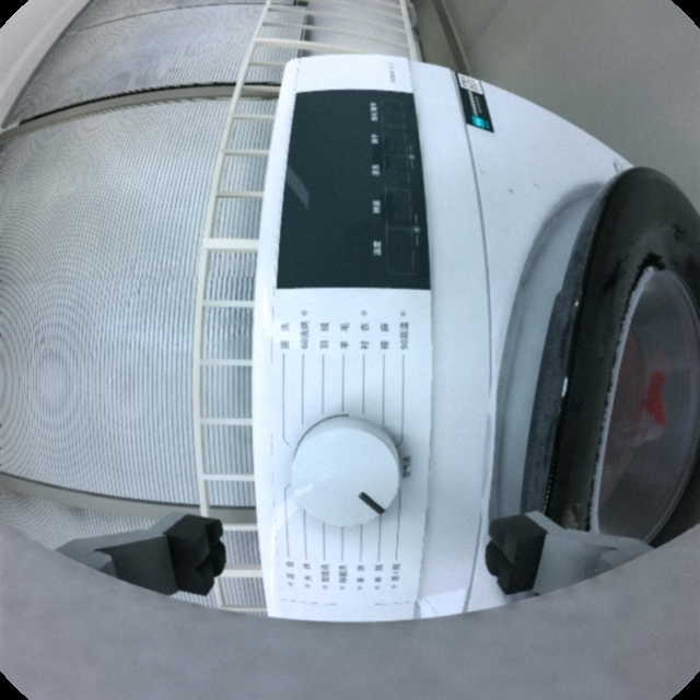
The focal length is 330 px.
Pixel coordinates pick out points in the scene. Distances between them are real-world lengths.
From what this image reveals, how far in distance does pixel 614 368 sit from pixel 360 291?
6.21 inches

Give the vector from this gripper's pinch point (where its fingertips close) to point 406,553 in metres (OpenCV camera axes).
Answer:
(0.031, 0.064, 0.084)

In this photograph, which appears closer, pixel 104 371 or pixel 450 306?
pixel 450 306

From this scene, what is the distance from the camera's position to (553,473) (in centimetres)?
13.3

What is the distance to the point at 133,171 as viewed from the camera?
1.180 meters

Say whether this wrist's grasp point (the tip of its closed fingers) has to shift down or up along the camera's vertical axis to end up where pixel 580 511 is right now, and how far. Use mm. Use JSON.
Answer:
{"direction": "down", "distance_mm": 37}

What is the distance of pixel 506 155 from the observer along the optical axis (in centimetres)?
19.4

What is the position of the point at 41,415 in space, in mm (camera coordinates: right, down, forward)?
(-1430, 301, 1015)

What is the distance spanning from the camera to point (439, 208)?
0.181 m

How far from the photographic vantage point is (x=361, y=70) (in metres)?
0.184

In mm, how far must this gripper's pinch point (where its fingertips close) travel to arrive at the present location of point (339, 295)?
126

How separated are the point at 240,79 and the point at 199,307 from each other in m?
1.092

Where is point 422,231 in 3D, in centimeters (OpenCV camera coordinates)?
(4.2, -6.8, 17.6)

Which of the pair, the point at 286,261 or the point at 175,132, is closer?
the point at 286,261

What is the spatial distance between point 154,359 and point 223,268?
1.555 feet

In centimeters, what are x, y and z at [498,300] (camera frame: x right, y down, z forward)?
(8.9, -3.0, 18.1)

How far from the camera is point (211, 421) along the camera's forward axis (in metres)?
1.016

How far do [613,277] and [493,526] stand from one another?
6.15 inches

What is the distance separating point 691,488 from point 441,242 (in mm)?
459

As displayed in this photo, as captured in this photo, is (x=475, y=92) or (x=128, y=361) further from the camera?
(x=128, y=361)

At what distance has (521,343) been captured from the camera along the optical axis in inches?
7.89

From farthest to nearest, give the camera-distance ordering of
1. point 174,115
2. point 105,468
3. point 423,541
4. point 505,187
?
point 174,115 → point 105,468 → point 505,187 → point 423,541

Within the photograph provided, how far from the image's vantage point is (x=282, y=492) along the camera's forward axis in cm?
16.8

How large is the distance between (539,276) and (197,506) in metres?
1.426

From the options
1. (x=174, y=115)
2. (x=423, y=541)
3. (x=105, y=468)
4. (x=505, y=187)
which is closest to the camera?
(x=423, y=541)

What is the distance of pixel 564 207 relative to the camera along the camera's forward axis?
8.78 inches

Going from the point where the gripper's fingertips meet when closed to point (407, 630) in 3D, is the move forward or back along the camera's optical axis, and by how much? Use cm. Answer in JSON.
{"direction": "back", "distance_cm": 5.1}
